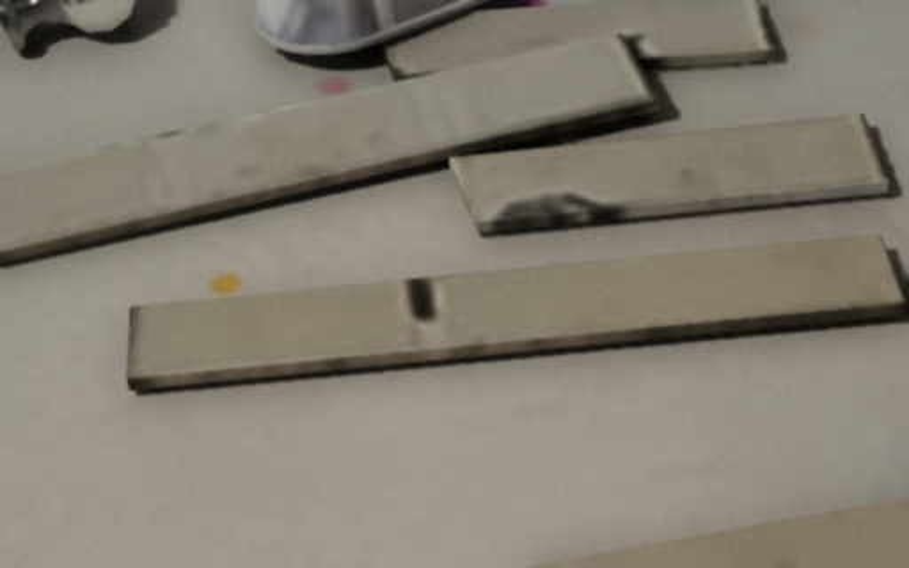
Input: Can u tell how long the medium beige divider at [403, 323] is
(in metres) No need to be exact.
Output: About 0.12 meters.
Input: Need depth of the short beige divider at [586, 196] from the camera. (in metres) No need to be exact.
Output: About 0.36 meters.
Input: Please report the distance between the lens and the medium beige divider at [403, 323]. (in metres) No need to be exact.
Output: About 0.34 meters.
